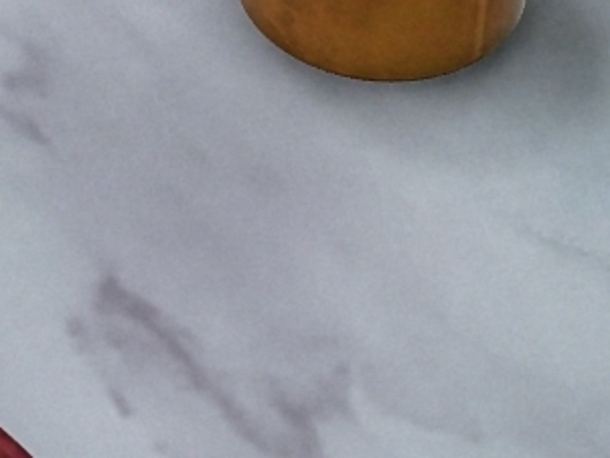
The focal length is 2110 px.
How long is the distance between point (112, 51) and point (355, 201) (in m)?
0.098

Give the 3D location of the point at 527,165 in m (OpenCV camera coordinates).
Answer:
(0.068, -0.019, 0.643)

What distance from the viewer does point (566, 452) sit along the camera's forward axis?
0.573 metres

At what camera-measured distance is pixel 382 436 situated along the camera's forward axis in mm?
574

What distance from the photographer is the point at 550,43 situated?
0.679m

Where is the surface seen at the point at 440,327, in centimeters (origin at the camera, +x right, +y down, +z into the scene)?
(3.9, 2.8, 60.0)

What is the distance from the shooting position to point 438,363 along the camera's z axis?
1.941 ft

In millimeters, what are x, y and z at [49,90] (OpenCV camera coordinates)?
(-79, -43, 656)

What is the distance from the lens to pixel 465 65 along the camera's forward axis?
66.8cm

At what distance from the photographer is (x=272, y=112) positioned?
0.654 metres

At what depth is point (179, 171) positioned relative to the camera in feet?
2.087

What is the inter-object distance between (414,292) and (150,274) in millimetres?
76

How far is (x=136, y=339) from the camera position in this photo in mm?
593

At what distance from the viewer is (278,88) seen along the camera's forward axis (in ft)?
2.169
